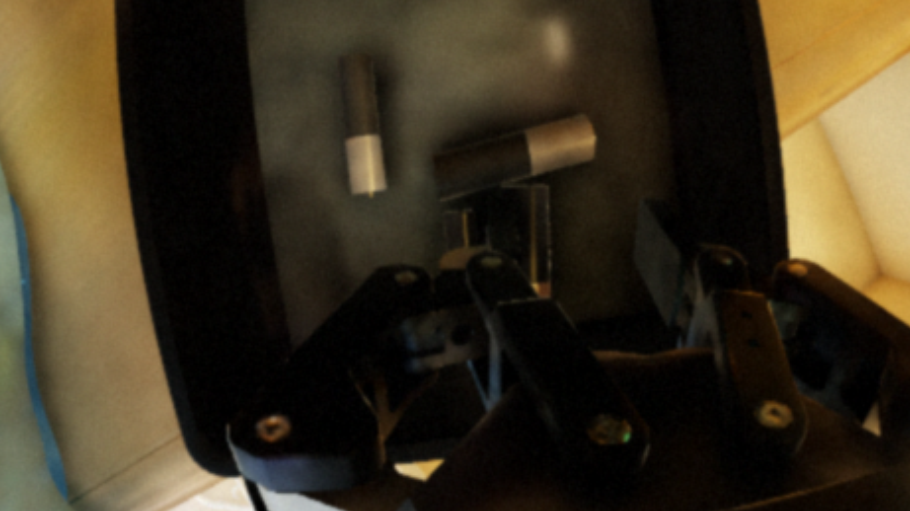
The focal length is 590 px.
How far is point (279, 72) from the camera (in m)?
0.176
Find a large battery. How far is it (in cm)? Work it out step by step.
Position in the image: (535, 158)
Edges: (434, 178), (593, 134)
Apparent size = √((593 − 434)² + (178 − 134)²) = 165 px
Actual size ≈ 4.8 cm
Distance from the camera = focal length × actual size / apparent size = 590 × 4.8 / 165 = 17.2 cm
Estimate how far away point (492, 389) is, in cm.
11.3
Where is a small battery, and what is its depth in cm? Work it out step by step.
Position in the image: (368, 174)
Edges: (353, 53), (369, 196)
Apparent size = √((369 − 353)² + (196 − 53)²) = 144 px
Actual size ≈ 4.4 cm
Distance from the camera = focal length × actual size / apparent size = 590 × 4.4 / 144 = 18.0 cm
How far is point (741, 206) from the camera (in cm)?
15.0
